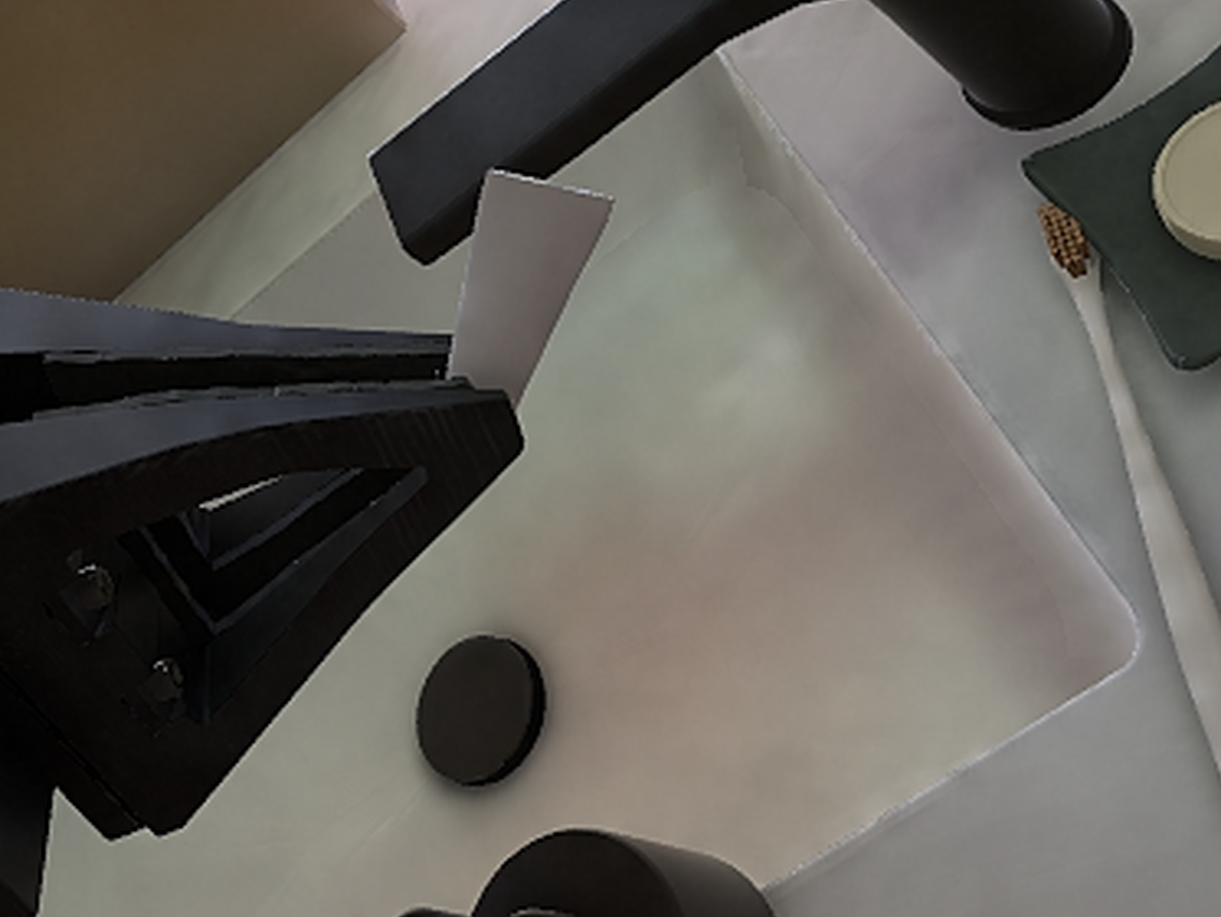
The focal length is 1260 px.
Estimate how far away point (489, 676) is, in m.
0.57
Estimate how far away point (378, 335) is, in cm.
20.0
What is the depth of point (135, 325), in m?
0.20
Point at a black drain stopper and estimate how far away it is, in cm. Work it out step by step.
Position in the image: (469, 679)
Opposite edges: (442, 773), (508, 642)
Apparent span = sqrt((508 - 442)^2 + (773 - 642)^2) = 147 px
Actual span ≈ 6.5 cm
Distance = focal length * actual span / apparent span = 1260 * 6.5 / 147 = 55.7 cm
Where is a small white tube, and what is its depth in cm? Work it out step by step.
Position in the image: (538, 224)
Opposite edges: (468, 259), (565, 305)
Apparent span = sqrt((565 - 468)^2 + (305 - 259)^2) = 107 px
Actual span ≈ 1.6 cm
Distance = focal length * actual span / apparent span = 1260 * 1.6 / 107 = 18.8 cm
